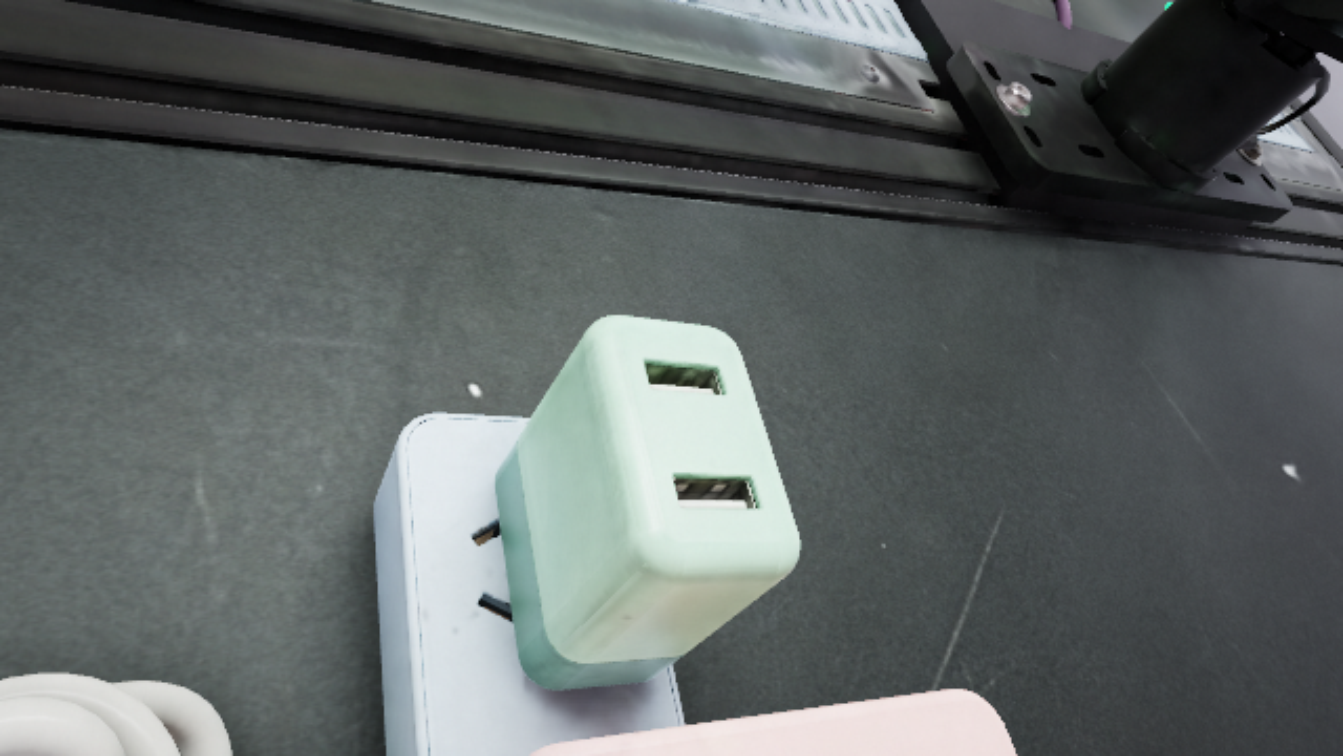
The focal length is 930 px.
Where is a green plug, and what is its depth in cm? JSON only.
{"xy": [611, 460], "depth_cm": 12.1}
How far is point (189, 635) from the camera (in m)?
0.152
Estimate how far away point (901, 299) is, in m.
0.298
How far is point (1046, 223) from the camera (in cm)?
36.9
